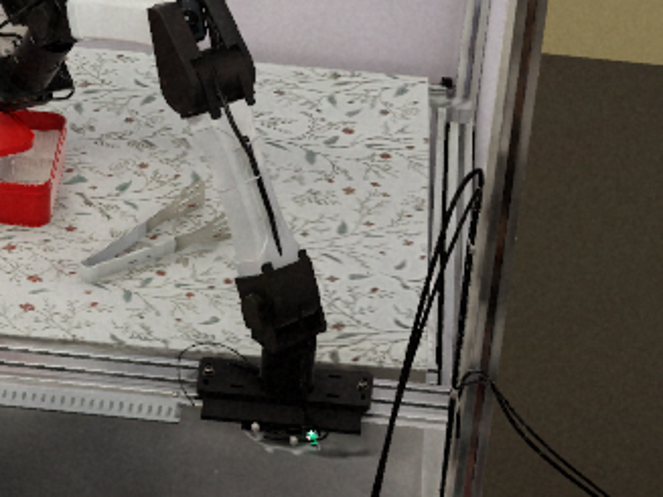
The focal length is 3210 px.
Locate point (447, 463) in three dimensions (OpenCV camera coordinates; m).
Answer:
(0.124, 0.230, 3.437)

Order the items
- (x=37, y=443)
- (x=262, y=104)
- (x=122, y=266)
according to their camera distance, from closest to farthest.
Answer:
(x=37, y=443)
(x=122, y=266)
(x=262, y=104)

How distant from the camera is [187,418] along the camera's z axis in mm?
3644

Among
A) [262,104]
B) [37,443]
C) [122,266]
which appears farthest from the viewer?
[262,104]

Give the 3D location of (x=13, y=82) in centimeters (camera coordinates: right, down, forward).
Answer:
(-38.7, -20.2, 389.3)

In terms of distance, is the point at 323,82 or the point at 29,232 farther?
the point at 323,82

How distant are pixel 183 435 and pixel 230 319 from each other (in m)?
0.244

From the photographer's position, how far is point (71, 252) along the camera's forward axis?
3.915 m

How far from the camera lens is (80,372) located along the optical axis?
371.2 centimetres

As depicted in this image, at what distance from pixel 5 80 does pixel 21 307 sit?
0.949 ft

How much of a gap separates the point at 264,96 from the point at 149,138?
20.0 cm

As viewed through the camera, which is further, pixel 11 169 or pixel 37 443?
pixel 11 169

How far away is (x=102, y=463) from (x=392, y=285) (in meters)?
0.522

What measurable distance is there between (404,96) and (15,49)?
64.8 centimetres

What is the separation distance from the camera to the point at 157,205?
402.3 cm

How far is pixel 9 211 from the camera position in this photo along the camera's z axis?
12.940 ft

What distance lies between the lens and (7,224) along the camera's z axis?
12.970ft

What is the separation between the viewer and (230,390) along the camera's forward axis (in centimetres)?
367.1

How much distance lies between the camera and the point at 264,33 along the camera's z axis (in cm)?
436.7

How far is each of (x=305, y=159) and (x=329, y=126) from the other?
9.4 cm

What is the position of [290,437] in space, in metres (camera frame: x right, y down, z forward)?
(-0.046, 0.213, 3.632)

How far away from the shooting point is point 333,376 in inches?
146.34

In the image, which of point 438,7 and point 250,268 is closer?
point 250,268
